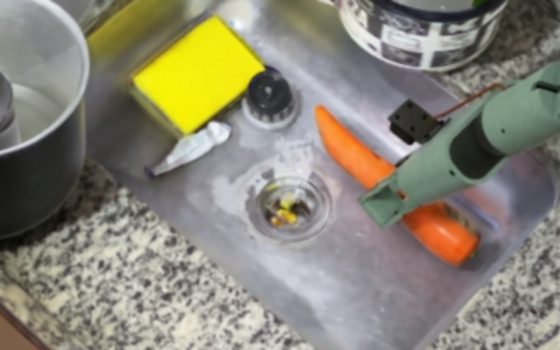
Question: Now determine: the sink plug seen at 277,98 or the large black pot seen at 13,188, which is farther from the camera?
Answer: the sink plug

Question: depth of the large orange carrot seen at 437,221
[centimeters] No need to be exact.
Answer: 107 cm

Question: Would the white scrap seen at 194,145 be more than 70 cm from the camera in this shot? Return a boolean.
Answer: true

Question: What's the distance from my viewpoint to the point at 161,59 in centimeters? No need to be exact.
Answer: 119 cm

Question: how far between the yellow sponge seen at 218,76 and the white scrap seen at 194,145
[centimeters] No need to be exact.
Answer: 7 cm

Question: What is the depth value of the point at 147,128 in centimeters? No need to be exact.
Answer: 119 cm

